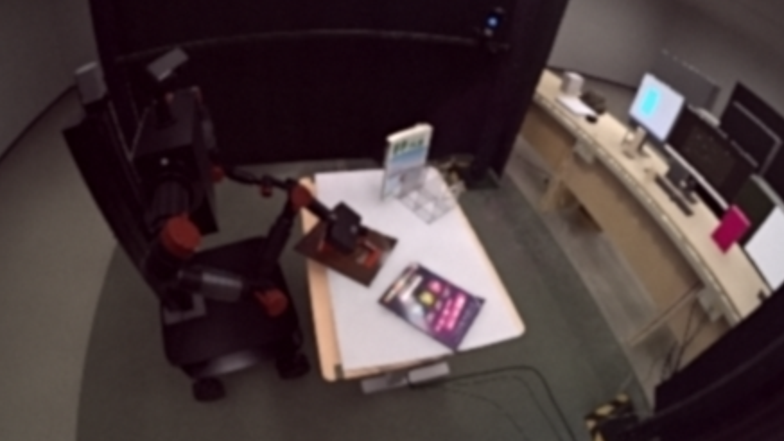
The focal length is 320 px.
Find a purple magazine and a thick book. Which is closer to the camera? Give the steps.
Purple magazine: pixel (451, 309), depth ≈ 86.3 cm
Thick book: pixel (397, 151), depth ≈ 105.9 cm
Compare the depths: 86.3 < 105.9
Closer to the camera: purple magazine
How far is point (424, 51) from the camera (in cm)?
182.1
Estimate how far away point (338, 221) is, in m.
0.905
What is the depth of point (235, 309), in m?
1.179
